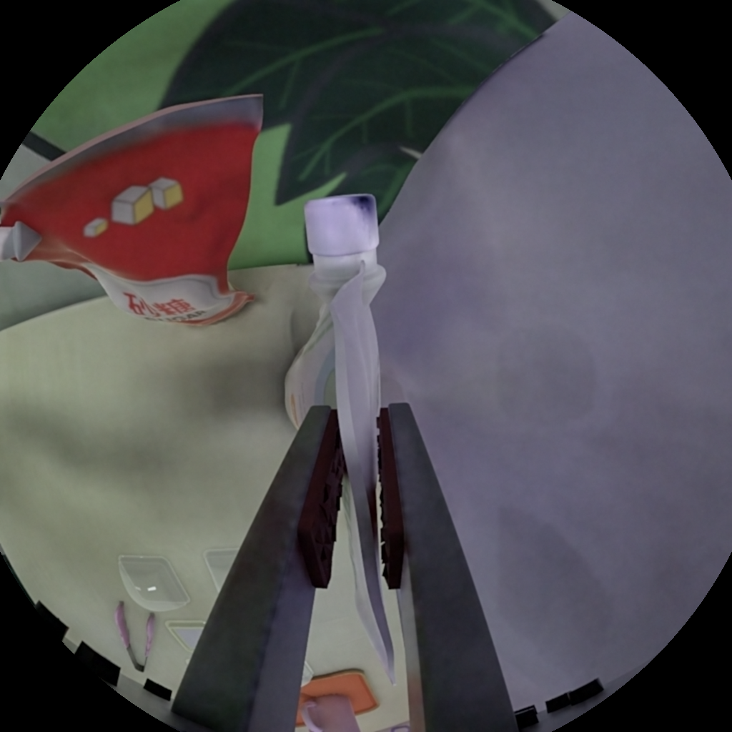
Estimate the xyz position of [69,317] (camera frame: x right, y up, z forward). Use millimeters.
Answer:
(-296, 49, 167)

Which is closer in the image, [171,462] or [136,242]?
[136,242]

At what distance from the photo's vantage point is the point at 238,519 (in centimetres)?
22.0

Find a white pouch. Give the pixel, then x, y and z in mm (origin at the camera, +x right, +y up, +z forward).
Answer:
(347, 343), at (-3, 3, 42)

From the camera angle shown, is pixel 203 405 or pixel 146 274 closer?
pixel 146 274

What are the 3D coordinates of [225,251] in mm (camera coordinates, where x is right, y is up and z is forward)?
(-58, 47, 100)

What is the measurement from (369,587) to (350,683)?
50.0cm

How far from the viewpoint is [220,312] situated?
6.90 inches

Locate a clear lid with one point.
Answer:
(150, 582)

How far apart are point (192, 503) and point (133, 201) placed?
9.82 inches

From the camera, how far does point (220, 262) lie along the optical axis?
104 millimetres

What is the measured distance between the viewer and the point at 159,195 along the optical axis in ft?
0.205

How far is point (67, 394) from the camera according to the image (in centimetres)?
16.6

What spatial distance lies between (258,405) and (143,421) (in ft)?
0.374

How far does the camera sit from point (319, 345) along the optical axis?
151mm

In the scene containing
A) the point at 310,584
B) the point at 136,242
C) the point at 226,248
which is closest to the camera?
the point at 310,584

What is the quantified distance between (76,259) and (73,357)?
174 millimetres

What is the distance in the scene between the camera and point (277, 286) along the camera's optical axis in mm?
237

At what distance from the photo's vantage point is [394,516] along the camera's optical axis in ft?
0.113
